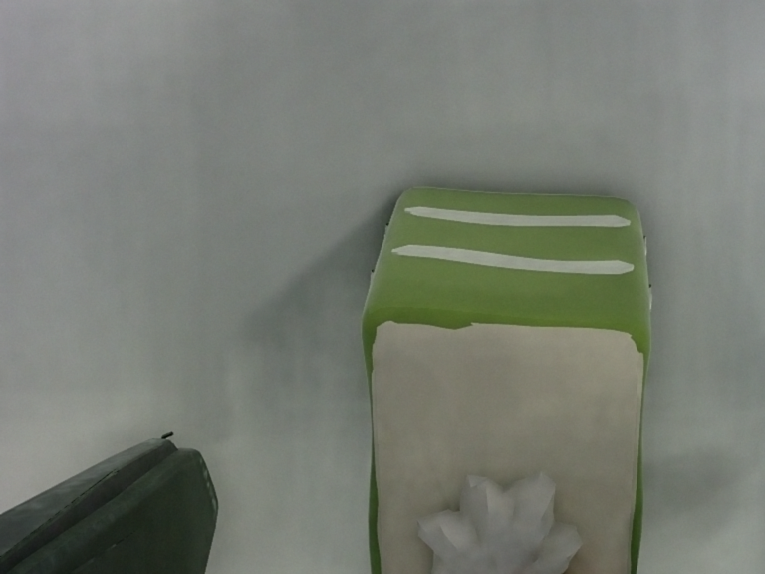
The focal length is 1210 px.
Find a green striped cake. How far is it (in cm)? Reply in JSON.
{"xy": [495, 340], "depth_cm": 11.3}
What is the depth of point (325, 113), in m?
0.141
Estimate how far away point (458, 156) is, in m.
0.143
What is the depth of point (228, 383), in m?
0.158
